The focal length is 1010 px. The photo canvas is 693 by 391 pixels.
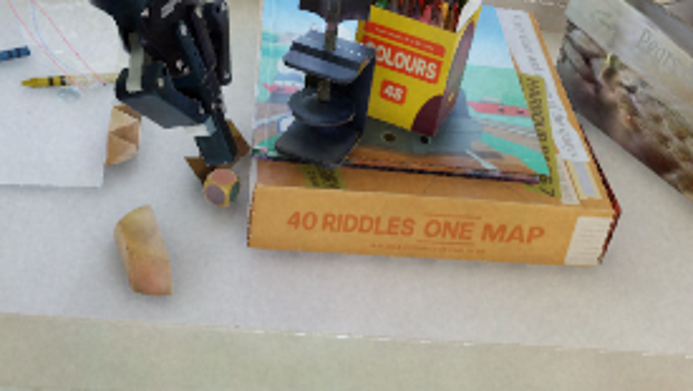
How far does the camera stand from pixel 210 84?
0.672 m

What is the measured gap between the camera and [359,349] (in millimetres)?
645

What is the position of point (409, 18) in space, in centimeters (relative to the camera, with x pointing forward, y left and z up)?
(67.3, -4.2, 11.8)

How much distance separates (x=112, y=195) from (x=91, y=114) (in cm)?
9.8

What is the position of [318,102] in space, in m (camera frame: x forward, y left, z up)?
(0.668, 0.018, 0.061)

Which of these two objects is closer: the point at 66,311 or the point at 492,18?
the point at 66,311

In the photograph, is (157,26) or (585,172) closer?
(157,26)

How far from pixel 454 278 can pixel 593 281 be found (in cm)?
10.3

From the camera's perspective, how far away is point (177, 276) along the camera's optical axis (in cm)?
66.2

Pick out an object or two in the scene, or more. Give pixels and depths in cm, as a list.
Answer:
- picture book [492,94]: 77.5 cm
- black clamp [331,107]: 66.7 cm
- tan rounded block [144,240]: 65.0 cm
- orange shallow box [318,205]: 67.4 cm

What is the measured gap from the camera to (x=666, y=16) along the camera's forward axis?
771 mm

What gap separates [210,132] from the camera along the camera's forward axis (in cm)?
67.4

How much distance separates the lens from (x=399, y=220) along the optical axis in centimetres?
68.5

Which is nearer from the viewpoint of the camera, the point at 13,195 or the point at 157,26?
the point at 157,26

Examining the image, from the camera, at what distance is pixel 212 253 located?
684 millimetres

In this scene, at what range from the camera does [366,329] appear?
64.4cm

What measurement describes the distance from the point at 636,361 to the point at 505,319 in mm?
93

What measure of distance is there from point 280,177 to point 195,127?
64 millimetres
